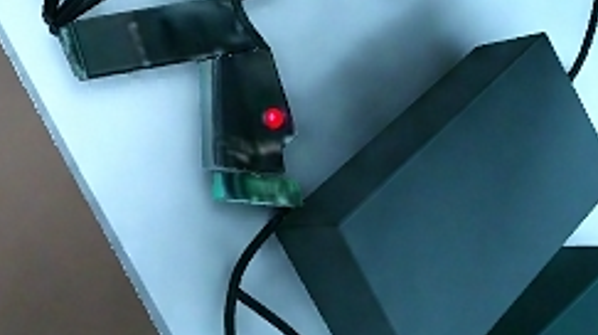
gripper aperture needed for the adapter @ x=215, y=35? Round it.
3 cm.
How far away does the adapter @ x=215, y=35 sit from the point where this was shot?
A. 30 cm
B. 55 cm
B
